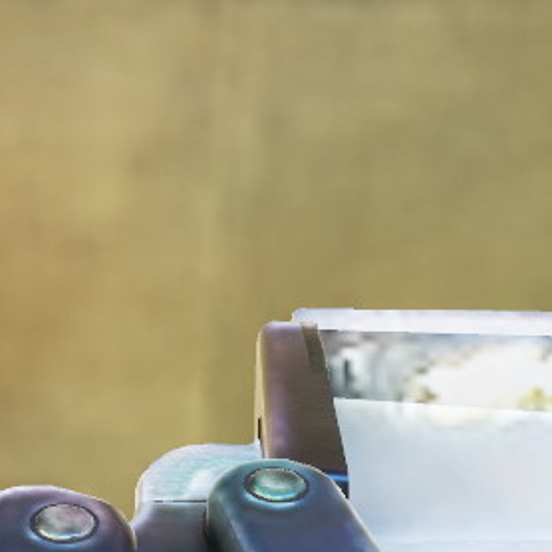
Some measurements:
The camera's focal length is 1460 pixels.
* **which nearer point (155, 421) or point (467, 549):** point (467, 549)
* **which nearer point (151, 241) or point (207, 531):** point (207, 531)
* **est. distance point (159, 42) to point (151, 241):** 0.06m
* **point (116, 382) z distance from camera:** 0.42m
* **camera depth of point (451, 46):** 0.40m
